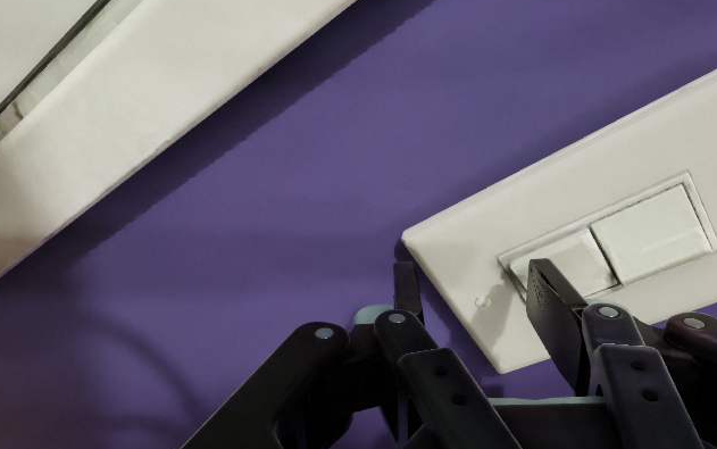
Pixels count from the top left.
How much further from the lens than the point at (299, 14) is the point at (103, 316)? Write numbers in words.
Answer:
One hundred nine millimetres.
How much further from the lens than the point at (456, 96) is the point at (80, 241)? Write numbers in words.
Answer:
Sixty-seven millimetres.
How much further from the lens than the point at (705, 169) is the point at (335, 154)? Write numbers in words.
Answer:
Thirty-six millimetres.
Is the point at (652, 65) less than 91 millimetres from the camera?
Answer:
Nope.
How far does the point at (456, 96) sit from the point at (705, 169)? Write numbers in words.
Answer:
Eighty-two millimetres.
